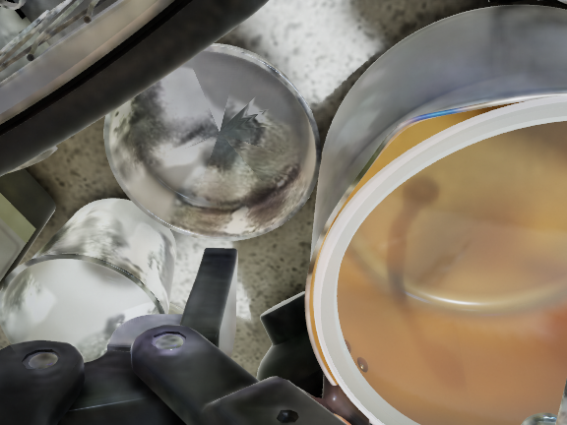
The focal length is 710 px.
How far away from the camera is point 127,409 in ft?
0.363

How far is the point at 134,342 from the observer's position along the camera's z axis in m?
0.114

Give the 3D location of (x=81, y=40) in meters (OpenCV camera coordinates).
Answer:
(-0.061, -0.052, 0.219)

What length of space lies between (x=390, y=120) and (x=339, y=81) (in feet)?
0.355

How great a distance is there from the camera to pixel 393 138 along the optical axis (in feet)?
0.969

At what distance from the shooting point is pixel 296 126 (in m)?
0.440

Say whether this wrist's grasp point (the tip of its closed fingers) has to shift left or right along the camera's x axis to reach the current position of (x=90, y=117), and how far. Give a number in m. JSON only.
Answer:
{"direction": "left", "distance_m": 0.097}

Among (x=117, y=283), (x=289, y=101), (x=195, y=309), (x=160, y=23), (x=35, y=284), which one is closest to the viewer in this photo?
(x=195, y=309)

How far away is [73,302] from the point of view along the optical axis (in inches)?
19.22

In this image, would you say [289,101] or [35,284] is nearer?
[289,101]

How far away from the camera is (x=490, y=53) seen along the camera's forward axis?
32.4cm

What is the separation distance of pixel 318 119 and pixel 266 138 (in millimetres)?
35

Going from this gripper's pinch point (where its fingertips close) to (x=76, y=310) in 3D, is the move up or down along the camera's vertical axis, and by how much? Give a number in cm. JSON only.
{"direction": "down", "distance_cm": 5.2}

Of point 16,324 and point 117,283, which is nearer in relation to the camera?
point 16,324

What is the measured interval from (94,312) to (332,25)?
25.1 centimetres

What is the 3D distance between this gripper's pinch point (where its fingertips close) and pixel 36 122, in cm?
13.9

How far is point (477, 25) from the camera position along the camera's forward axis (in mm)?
359

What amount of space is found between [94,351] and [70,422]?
0.377 meters

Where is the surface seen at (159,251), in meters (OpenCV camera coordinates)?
(-0.078, 0.025, 0.452)

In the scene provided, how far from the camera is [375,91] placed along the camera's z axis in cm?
36.5

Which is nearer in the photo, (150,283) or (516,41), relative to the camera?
(516,41)

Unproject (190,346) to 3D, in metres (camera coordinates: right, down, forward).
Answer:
(-0.015, 0.021, 0.113)

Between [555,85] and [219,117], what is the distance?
0.706ft

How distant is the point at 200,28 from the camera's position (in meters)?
0.217

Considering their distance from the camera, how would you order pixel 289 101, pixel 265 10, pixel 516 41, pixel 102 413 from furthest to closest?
pixel 289 101 → pixel 265 10 → pixel 516 41 → pixel 102 413

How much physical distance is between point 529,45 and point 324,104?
0.140 m

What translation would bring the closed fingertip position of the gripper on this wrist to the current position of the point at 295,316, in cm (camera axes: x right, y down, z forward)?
(-2.4, 5.5, 30.1)
